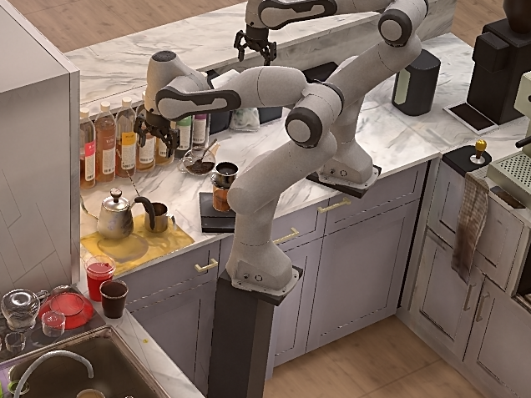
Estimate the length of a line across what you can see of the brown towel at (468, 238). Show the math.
Actual size ≈ 41.5 cm
Opposite edges: (461, 279), (481, 167)
Size in the image = √((481 - 461)² + (279 - 167)²) = 114 px
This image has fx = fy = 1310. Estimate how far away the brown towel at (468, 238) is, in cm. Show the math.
Distance = focal length · actual size / size in the image = 1310 · 41.5 / 114 = 476.9 cm
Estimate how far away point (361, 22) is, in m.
4.80
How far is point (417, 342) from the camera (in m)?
5.05
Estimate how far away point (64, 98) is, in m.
3.47
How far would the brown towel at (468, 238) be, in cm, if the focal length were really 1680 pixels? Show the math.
Distance = focal length · actual size / size in the image = 1680 · 41.5 / 114 = 611.6 cm
